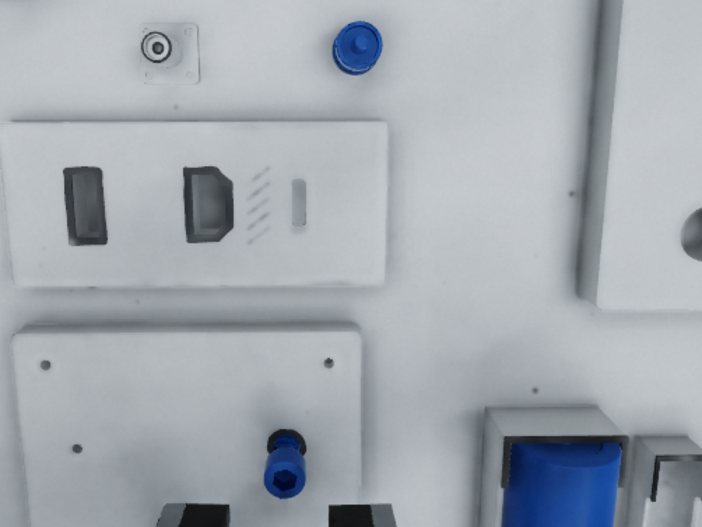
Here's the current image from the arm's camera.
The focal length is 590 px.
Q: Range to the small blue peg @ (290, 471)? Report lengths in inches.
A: 7.2
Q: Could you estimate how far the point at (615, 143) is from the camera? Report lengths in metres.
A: 0.176
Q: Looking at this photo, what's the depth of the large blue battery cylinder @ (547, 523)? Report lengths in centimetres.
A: 18.4
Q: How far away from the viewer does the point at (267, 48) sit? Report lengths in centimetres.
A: 17.6
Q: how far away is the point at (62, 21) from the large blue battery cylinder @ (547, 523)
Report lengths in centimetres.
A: 20.9
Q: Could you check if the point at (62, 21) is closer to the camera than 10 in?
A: yes
